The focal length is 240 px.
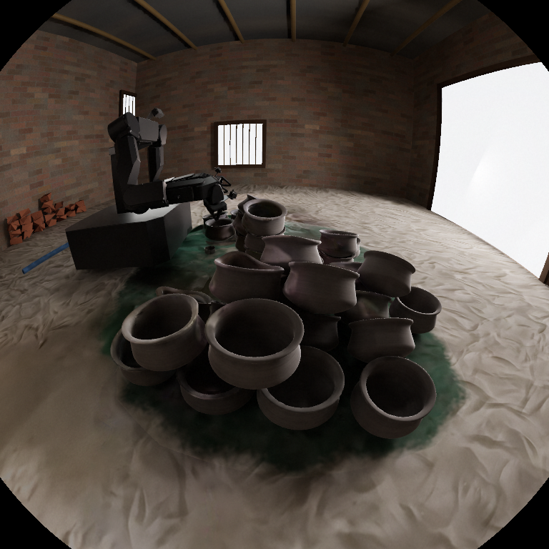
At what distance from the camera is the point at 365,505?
0.842 feet

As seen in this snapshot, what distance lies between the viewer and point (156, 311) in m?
0.508

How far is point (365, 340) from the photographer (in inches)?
19.83

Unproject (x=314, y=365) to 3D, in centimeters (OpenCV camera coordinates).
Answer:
(9.5, 21.5, 52.1)

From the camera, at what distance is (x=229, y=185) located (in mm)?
1351

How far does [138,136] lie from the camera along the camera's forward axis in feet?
2.523

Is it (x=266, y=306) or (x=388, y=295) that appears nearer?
(x=266, y=306)

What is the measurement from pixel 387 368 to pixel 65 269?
5.317 ft

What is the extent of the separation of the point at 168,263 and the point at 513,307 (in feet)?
5.999

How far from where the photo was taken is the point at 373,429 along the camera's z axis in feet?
1.192

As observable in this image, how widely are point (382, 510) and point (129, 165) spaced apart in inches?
49.14

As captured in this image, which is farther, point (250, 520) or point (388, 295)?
point (388, 295)

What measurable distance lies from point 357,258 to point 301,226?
1.935 feet

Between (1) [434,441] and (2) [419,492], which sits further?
(1) [434,441]

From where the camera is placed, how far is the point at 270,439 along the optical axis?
0.401 m

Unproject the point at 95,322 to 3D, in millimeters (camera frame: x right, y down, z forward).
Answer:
(-654, 174, 674)

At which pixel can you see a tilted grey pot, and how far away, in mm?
(168, 317), 534 mm

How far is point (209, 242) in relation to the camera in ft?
4.488
